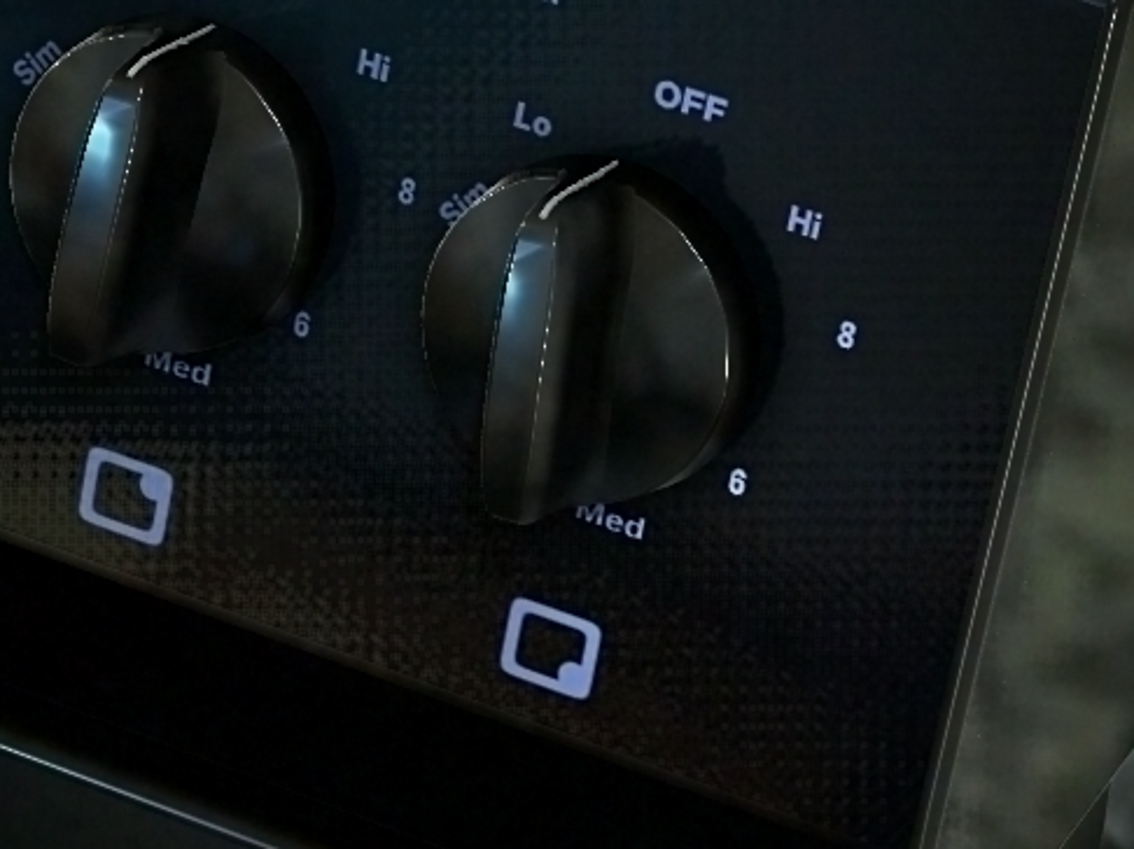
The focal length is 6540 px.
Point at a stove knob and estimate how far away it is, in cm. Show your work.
Pixel: (220, 199)
Edge pixels: (129, 18), (215, 346)
Size in pixels = √((215 − 129)² + (346 − 18)²) = 339 px
Actual size ≈ 5.1 cm
Distance = focal length × actual size / size in pixels = 6540 × 5.1 / 339 = 98.4 cm
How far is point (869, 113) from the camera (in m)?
0.935
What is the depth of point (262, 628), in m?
1.003
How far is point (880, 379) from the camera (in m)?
0.944
